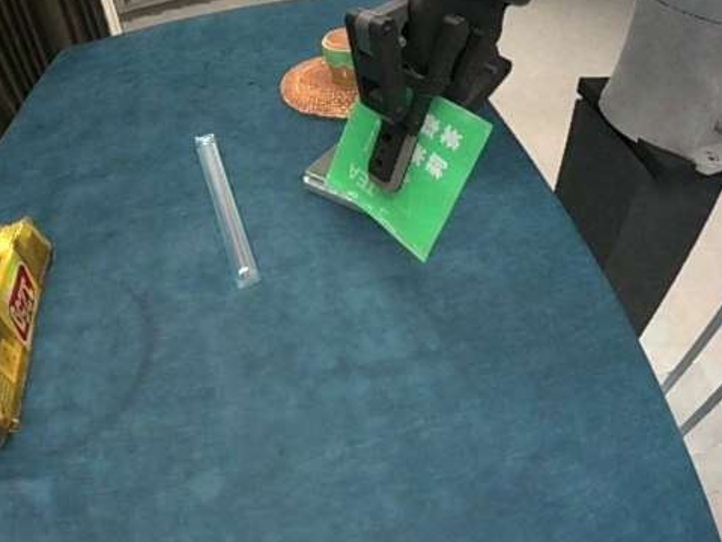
Please identify which of pixel <328, 490> and the yellow biscuit pack near <8, 310> is nearest the camera.
Pixel <328, 490>.

Find the difference in distance from the camera, pixel <662, 170> versus pixel <467, 146>.
Approximately 0.160 metres.

Of pixel <291, 380> and the clear wrapped straw near <244, 253>, which is a longer way from the camera?
The clear wrapped straw near <244, 253>.

Pixel <339, 494> — depth?
Approximately 0.264 metres.

